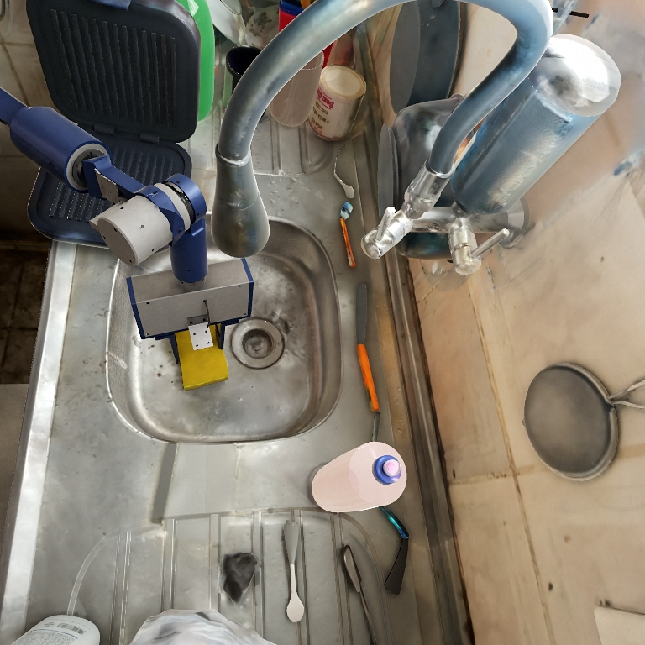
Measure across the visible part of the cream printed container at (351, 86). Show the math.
True span ≈ 7.9 cm
Edge pixels: (315, 96), (359, 108)
Apparent span = sqrt((359 - 315)^2 + (108 - 96)^2) = 46 px
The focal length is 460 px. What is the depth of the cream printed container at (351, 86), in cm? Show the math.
Depth = focal length * true span / apparent span = 460 * 7.9 / 46 = 79.0 cm
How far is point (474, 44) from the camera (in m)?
0.56
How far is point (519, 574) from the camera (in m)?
0.46
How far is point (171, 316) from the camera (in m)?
0.61
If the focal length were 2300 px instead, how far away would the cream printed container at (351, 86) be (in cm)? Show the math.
Depth = focal length * true span / apparent span = 2300 * 7.9 / 46 = 395.0 cm
